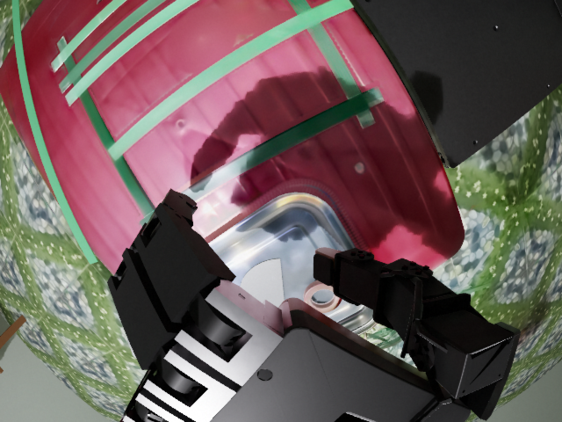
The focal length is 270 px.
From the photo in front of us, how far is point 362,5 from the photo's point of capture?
26.1cm

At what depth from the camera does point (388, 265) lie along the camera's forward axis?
0.154m

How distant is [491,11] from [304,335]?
0.509 meters

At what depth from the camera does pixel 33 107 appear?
223 millimetres

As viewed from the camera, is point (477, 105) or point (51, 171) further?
point (477, 105)

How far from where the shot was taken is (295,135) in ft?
0.792

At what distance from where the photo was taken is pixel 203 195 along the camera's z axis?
0.263 m

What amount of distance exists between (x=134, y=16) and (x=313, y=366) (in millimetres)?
327

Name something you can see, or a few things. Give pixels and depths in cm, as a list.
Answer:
- long green strip (50, 169): 25.2 cm

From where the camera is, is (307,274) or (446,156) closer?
(307,274)

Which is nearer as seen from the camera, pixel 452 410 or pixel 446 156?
pixel 452 410

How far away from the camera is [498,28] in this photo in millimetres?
249

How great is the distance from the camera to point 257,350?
0.079m

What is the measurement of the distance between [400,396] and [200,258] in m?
0.099

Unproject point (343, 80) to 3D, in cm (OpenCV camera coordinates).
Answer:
(5.9, -12.2, 22.3)

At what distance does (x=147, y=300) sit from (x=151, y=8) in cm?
27.5

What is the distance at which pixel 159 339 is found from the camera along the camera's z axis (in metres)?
0.086

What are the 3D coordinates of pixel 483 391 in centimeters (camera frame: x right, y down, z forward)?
(9.6, 8.6, 7.9)
